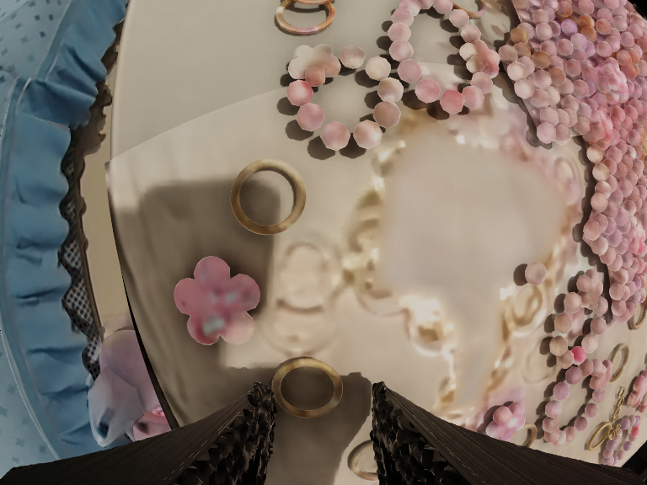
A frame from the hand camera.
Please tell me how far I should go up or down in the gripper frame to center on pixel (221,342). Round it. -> Move the gripper 2 centimeters up.
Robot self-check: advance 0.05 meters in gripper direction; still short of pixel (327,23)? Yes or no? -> No
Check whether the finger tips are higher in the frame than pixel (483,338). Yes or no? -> No.
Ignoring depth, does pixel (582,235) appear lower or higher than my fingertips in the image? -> Pixel (582,235) is higher in the image.
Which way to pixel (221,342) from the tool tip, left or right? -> Hmm, left.
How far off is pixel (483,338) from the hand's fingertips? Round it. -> About 6 centimeters.
